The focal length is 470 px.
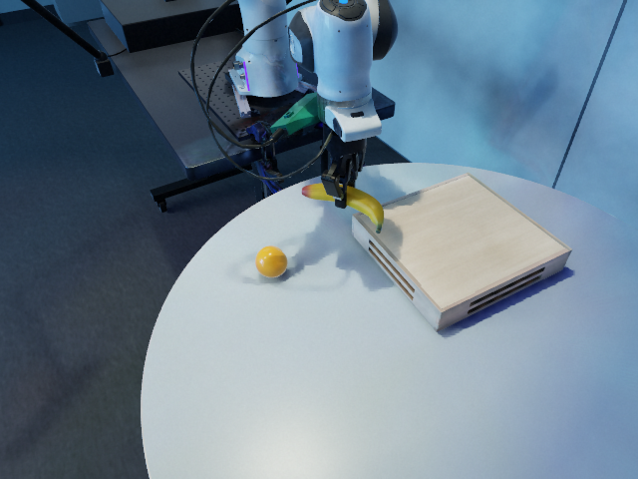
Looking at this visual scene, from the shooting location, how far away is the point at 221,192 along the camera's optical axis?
234.1 cm

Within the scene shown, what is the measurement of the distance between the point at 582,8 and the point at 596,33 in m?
0.088

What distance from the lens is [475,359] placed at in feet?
2.444

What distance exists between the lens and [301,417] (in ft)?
2.237

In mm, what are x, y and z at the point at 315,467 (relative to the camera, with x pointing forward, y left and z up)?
(630, 5, -307)

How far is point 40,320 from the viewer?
5.825 feet

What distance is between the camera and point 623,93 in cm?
140.4

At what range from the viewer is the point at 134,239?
2.102m

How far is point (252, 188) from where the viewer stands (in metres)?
2.359

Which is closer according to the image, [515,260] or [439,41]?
[515,260]

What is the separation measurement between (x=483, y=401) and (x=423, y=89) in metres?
1.779

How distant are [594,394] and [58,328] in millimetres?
1737

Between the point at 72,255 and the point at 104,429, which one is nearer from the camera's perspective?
the point at 104,429

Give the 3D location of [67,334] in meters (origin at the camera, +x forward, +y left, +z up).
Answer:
(1.724, 0.925, -0.350)

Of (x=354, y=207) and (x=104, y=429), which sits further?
(x=104, y=429)

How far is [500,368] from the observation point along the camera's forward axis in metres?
0.732

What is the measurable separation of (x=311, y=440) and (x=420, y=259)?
1.179 ft
